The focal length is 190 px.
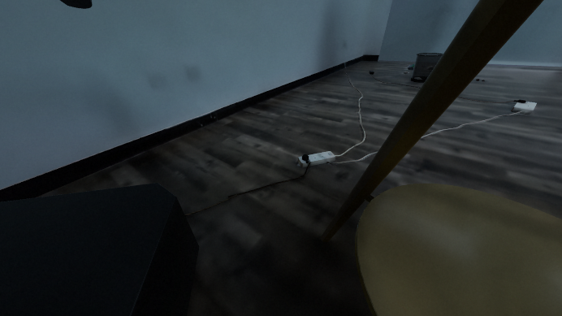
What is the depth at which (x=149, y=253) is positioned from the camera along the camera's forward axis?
1.007 feet

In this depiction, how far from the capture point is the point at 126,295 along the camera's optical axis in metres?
0.256

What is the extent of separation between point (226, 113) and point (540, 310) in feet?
5.020

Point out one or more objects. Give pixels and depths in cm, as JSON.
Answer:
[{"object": "white power strip", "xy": [317, 159], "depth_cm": 91.5}]

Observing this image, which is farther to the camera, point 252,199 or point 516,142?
point 516,142

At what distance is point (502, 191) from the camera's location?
0.772 meters

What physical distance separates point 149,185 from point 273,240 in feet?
1.284

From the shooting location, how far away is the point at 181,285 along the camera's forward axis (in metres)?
0.392

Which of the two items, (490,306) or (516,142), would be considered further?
(516,142)

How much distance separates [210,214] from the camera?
0.679 metres

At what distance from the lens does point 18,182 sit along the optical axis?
0.710 metres

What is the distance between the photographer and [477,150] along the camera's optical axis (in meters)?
1.013

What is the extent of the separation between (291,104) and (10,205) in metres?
1.594

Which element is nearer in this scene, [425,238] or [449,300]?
[449,300]

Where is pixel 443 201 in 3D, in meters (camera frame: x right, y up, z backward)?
(0.299, -0.082, -0.362)

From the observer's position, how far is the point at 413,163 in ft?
3.042

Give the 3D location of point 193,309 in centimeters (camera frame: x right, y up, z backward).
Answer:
(-22.0, -37.2, -44.5)

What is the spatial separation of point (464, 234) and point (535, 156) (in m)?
1.150
